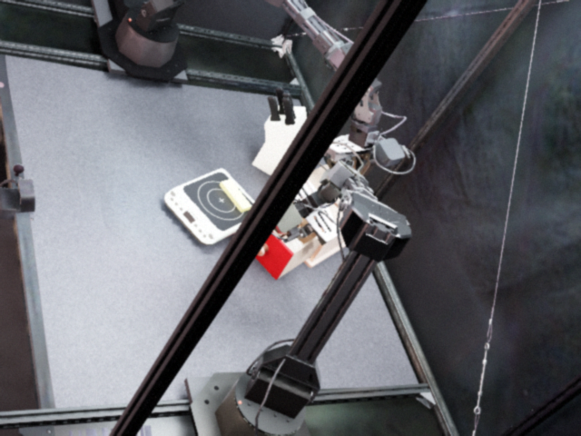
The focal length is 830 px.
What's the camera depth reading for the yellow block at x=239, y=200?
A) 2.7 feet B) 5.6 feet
B
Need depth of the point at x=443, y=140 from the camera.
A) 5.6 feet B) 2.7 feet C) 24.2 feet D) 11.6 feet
A
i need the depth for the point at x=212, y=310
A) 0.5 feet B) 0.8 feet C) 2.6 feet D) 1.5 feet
C
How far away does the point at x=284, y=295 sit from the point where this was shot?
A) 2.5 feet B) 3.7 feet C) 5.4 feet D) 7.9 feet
C
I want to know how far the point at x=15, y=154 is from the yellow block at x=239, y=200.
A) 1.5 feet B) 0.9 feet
A
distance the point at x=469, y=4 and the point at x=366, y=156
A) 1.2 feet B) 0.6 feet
A
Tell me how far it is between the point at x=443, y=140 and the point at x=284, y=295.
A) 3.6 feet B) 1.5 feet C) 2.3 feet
B
